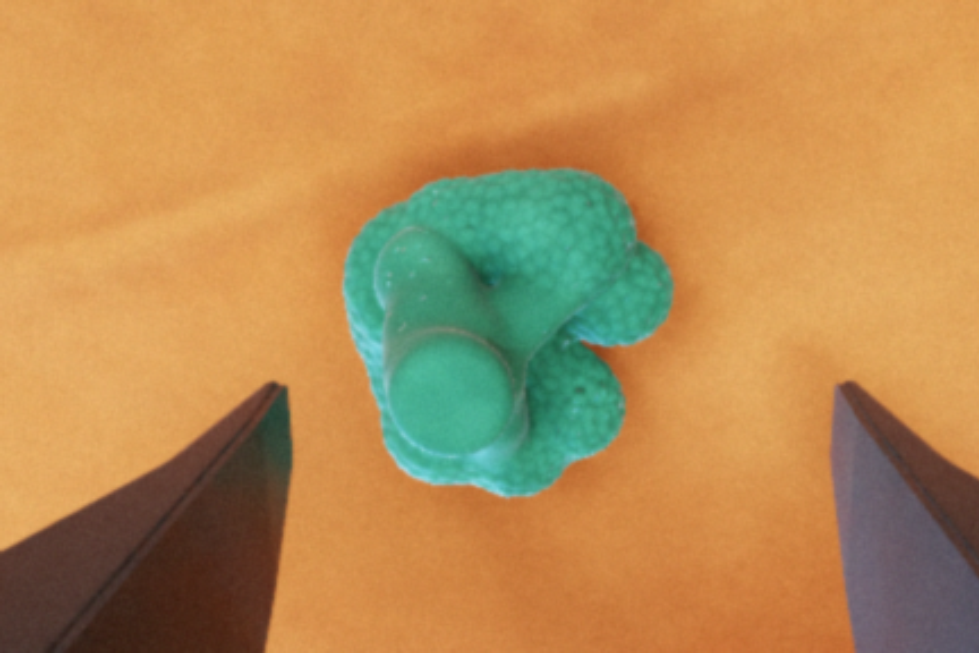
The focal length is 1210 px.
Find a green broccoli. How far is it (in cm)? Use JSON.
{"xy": [504, 302], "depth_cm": 16.9}
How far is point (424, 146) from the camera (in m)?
0.187
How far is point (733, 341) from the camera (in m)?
0.211
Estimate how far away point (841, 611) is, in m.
0.246
